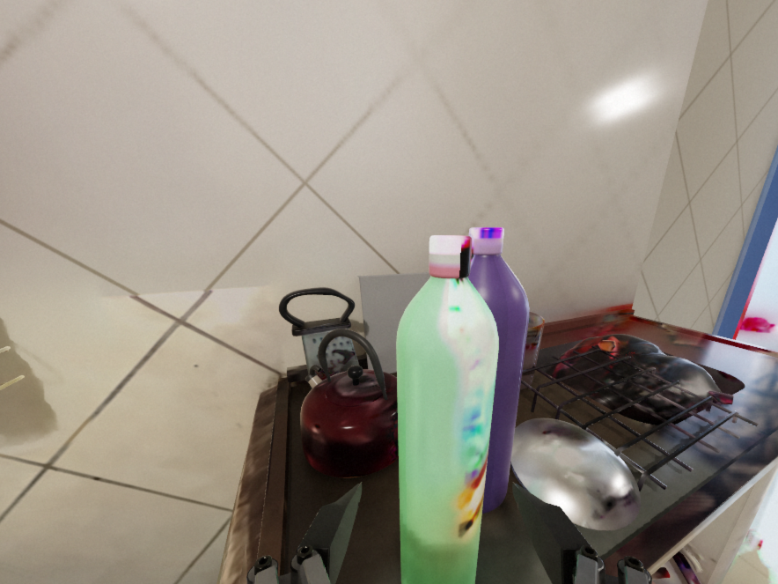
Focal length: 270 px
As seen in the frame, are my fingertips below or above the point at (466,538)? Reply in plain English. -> In the frame, the fingertips are above the point at (466,538).
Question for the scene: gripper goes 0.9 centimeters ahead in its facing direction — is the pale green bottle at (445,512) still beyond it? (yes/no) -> Yes
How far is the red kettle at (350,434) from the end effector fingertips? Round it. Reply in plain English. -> The fingertips are 22 centimeters from the red kettle at (350,434).
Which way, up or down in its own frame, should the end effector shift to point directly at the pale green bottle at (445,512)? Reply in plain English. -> For pointing at the pale green bottle at (445,512), the required vertical shift in the gripper's own frame is down.
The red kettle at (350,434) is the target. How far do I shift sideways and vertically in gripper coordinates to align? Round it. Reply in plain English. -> Aligning the claw with the red kettle at (350,434) in the gripper's frame takes 10 centimeters to the left and 4 centimeters down.
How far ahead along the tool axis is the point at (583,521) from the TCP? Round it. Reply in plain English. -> I'd say 14 centimeters.
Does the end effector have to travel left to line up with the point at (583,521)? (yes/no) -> No
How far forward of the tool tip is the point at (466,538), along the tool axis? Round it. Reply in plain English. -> Something like 4 centimeters.
